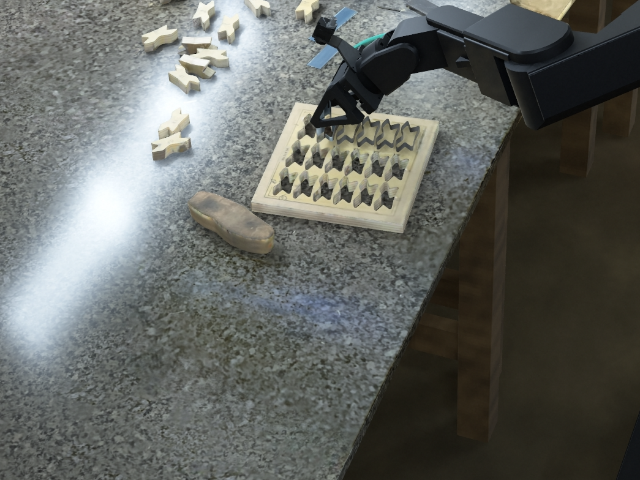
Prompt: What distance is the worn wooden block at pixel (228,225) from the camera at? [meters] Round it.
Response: 2.3

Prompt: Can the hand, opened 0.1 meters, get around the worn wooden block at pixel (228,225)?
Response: Yep.

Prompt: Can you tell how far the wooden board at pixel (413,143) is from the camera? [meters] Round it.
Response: 2.5

